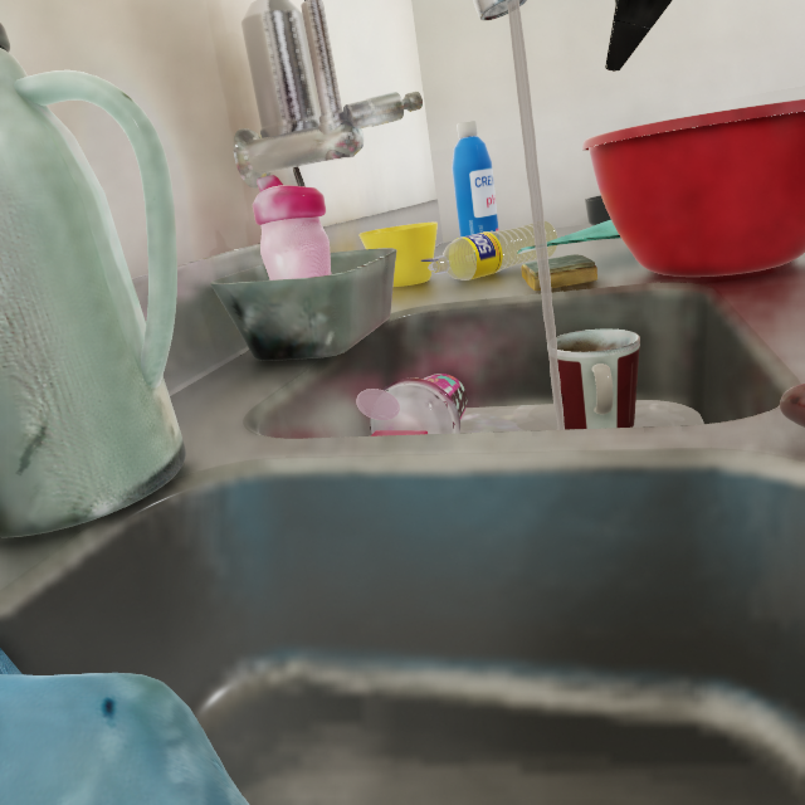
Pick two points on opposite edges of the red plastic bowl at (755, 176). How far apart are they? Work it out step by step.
Actual span ≈ 15.7 cm
Opposite edges: (692, 115), (716, 276)
Span in the image = √((716 − 692)² + (276 − 115)²) = 163 px
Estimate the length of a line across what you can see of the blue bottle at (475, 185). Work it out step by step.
Actual span ≈ 6.1 cm
Opposite edges: (454, 188), (494, 183)
Span in the image = √((494 − 454)² + (188 − 183)²) = 40 px
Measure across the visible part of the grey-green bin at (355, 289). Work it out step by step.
Actual span ≈ 7.3 cm
Opposite edges: (305, 278), (319, 358)
Span in the image = √((319 − 305)² + (358 − 278)²) = 81 px
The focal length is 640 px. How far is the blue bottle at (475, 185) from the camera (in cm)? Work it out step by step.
Depth = focal length × actual span / span in the image = 640 × 6.1 / 40 = 97.6 cm
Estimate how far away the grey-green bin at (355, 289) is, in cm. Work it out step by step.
Depth = focal length × actual span / span in the image = 640 × 7.3 / 81 = 57.7 cm
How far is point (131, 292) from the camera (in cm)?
32.7
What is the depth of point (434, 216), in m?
1.416
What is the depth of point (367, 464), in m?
0.338
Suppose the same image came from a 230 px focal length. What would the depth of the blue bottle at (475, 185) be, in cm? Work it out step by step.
Depth = focal length × actual span / span in the image = 230 × 6.1 / 40 = 35.1 cm
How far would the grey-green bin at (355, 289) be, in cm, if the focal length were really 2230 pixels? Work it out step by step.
Depth = focal length × actual span / span in the image = 2230 × 7.3 / 81 = 201.0 cm
